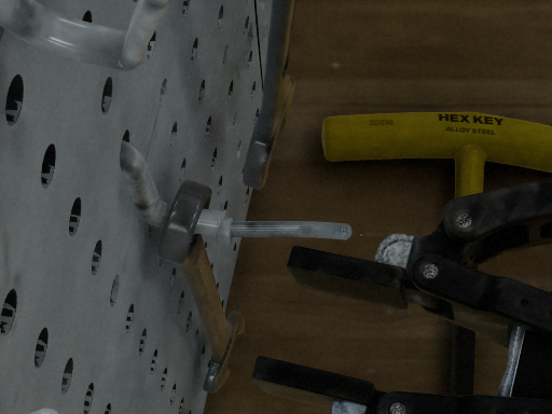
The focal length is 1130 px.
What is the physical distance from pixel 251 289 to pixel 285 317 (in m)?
0.019

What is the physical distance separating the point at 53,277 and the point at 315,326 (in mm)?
285

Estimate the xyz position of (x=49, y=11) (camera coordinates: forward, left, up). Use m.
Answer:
(0.140, 0.028, 0.024)

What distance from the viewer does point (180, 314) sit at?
36.4 cm

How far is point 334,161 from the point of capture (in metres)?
0.495

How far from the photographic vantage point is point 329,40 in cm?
52.5

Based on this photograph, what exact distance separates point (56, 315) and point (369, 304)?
0.937 feet

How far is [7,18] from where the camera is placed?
0.443ft

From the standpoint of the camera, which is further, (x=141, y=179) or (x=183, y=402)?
(x=183, y=402)

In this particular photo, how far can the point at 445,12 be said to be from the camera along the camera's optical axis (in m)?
0.530

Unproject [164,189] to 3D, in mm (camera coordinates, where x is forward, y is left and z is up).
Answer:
(299, 30, 5)

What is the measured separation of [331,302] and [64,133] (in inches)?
11.83

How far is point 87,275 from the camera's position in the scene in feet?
0.751

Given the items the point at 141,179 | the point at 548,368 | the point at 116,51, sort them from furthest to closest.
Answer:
the point at 548,368 > the point at 141,179 > the point at 116,51

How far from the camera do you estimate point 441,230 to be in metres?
0.353

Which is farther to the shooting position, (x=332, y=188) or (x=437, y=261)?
(x=332, y=188)

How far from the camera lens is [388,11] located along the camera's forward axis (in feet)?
1.739
